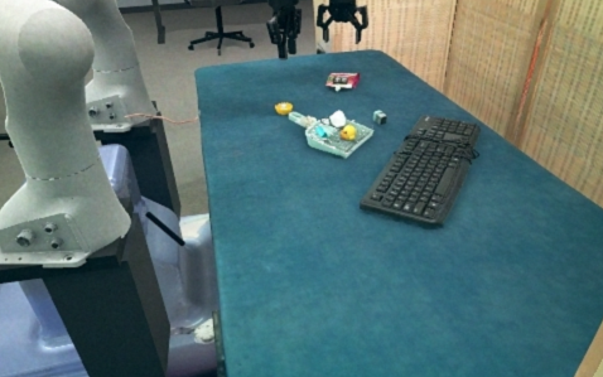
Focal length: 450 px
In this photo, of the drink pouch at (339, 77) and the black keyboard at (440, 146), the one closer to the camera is the black keyboard.
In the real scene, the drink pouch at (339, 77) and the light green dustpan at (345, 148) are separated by 44 centimeters, point to point.
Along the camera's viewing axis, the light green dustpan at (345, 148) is 102 centimeters out.
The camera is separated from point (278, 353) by 58 centimeters.
